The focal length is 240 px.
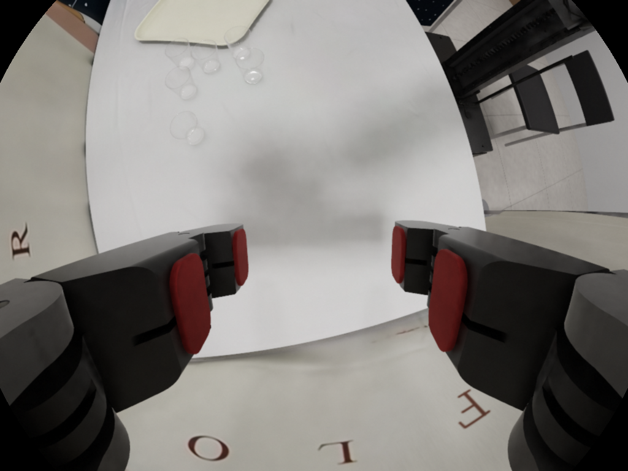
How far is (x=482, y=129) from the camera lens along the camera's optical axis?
26.38 inches

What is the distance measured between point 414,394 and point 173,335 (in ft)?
0.813

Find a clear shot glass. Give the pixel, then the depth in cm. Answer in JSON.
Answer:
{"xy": [186, 129], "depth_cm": 23.8}

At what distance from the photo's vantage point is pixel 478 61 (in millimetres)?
451

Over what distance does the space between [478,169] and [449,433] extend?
1.404 m

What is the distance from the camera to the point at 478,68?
1.600 ft

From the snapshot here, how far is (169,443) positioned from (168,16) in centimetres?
56.3

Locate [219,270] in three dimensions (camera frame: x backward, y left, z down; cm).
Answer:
(-12.8, 5.4, 2.0)

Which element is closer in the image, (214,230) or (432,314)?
(432,314)

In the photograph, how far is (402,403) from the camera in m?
0.196

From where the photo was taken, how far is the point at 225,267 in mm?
130

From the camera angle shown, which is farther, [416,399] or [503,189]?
[503,189]

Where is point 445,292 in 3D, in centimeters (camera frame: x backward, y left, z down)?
(-7.2, -4.5, 1.9)

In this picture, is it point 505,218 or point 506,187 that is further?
point 506,187

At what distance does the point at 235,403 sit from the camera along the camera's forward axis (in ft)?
0.677

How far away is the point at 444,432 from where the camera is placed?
14.3 centimetres

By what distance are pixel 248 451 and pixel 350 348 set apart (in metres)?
0.198

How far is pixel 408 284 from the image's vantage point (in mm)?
130
